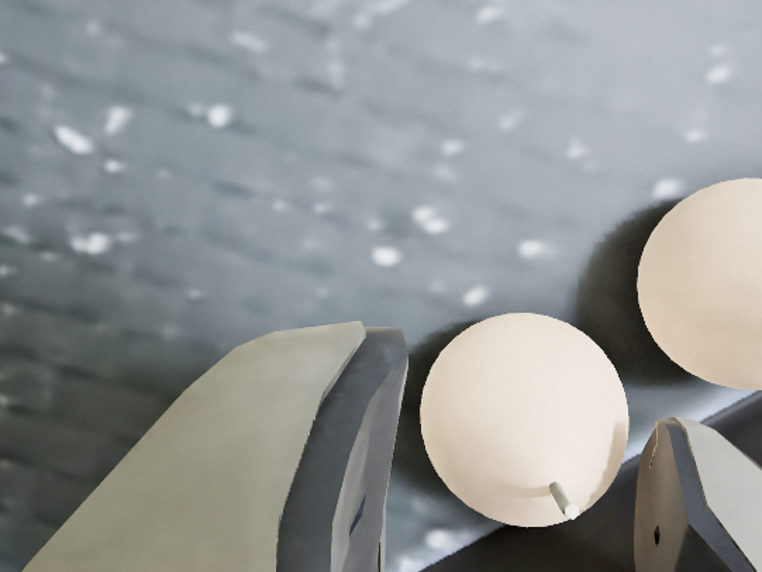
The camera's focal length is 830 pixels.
Relative to the end effector, the spot at [169, 343] falls on the left.
Along the gripper's pointing direction, the spot at [207, 354] lies ahead of the fingertips by 21 millimeters.
Measured sideways from the fingers, the position of the spot at [207, 354] is 39 millimeters left.
